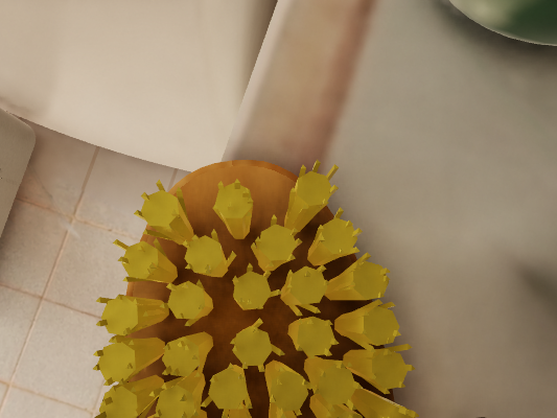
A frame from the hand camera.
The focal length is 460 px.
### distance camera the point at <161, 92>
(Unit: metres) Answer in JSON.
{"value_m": 0.633}

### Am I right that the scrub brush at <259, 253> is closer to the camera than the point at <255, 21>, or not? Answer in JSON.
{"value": true}

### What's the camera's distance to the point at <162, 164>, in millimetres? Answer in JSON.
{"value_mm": 1180}

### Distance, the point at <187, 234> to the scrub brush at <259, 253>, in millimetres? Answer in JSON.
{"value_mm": 18}

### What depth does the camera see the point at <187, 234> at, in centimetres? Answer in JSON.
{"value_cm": 9.7}

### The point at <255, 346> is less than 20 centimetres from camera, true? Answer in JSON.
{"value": true}

